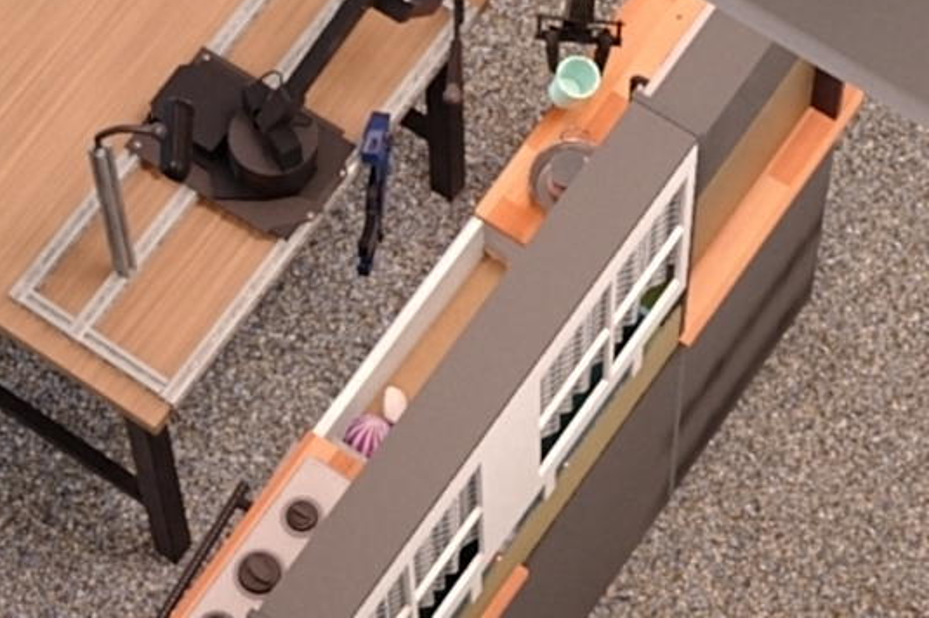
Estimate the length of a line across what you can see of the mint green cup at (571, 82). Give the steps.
Physical size ~ 6.4 cm
Opposite edges: (553, 100), (592, 62)
Size in the image = sqrt((592 - 553)**2 + (100 - 62)**2) = 54 px
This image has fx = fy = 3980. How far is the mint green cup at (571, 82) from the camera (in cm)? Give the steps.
Distance = focal length * physical size / size in the image = 3980 * 6.4 / 54 = 471.7 cm
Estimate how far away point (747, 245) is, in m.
4.497
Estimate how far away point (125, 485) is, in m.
4.805
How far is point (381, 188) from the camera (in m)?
4.608
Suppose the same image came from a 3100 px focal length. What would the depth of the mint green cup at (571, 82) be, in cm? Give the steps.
Distance = focal length * physical size / size in the image = 3100 * 6.4 / 54 = 367.4 cm
